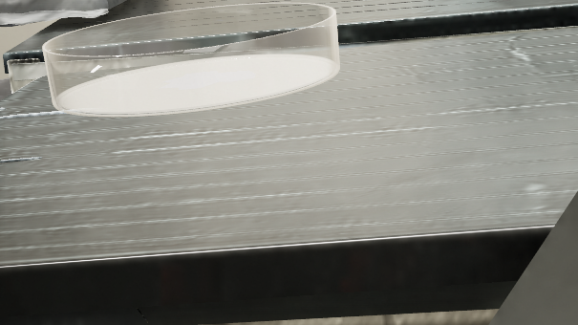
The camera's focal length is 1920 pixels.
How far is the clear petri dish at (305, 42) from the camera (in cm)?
57.0
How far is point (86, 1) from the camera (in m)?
0.789
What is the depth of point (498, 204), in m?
0.408
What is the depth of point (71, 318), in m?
0.405
